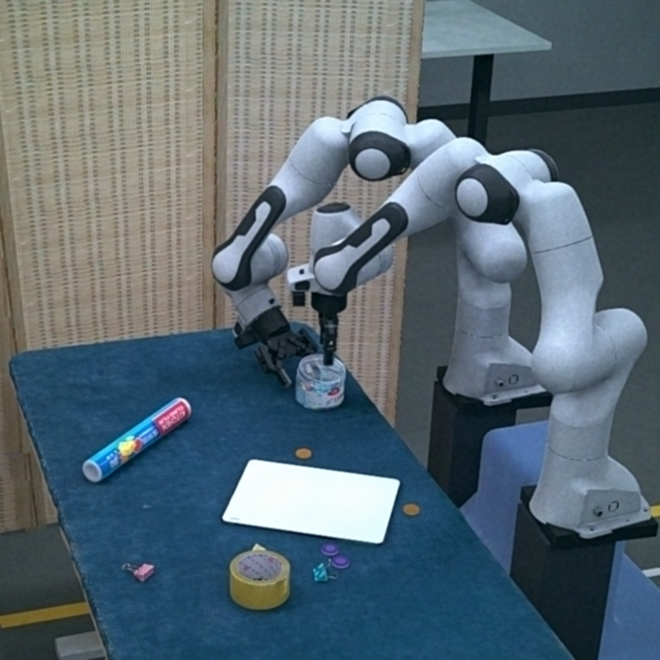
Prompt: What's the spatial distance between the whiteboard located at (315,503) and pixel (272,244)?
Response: 0.62 metres

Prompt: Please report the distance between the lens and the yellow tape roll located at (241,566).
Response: 2.47 metres

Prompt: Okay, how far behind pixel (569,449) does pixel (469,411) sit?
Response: 0.47 metres

